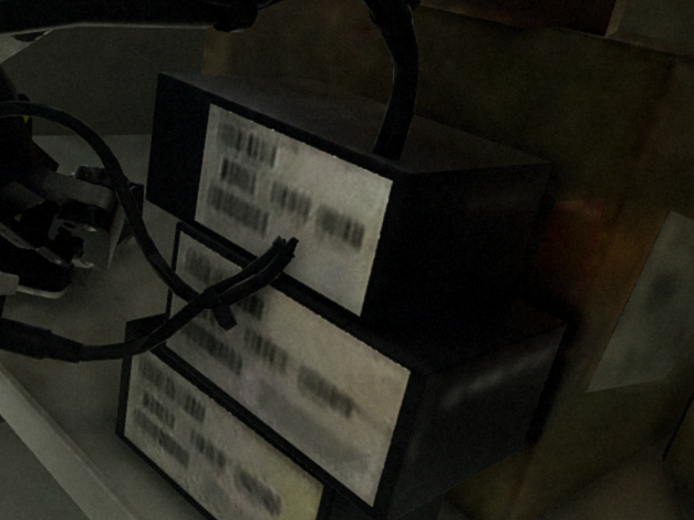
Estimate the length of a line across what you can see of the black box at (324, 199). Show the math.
Actual span ≈ 12.9 cm
Edge pixels: (151, 139), (519, 267)
Span in pixels = √((519 − 151)² + (267 − 139)²) = 390 px
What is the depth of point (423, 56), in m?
0.291
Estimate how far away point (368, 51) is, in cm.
31.0
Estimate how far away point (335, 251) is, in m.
0.211
